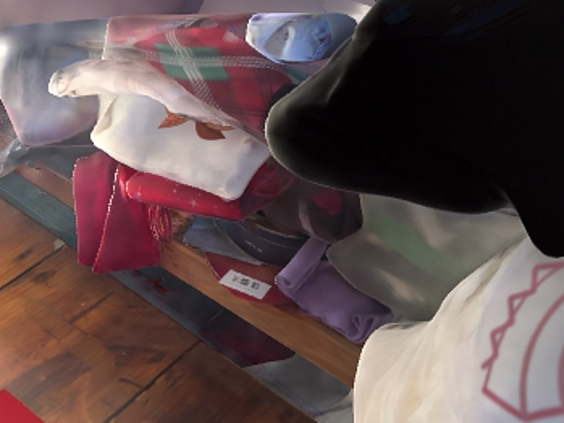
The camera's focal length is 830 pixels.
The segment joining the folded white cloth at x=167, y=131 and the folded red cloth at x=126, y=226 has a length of 0.118 m.
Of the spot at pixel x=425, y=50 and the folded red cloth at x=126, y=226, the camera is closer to the spot at pixel x=425, y=50.
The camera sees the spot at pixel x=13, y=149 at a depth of 0.834 m.
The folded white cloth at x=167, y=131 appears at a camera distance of 0.704 m.
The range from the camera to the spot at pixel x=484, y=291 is 0.569 m.
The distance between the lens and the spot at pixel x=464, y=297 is 0.588 m.
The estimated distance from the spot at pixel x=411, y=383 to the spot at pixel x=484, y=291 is 0.079 m.
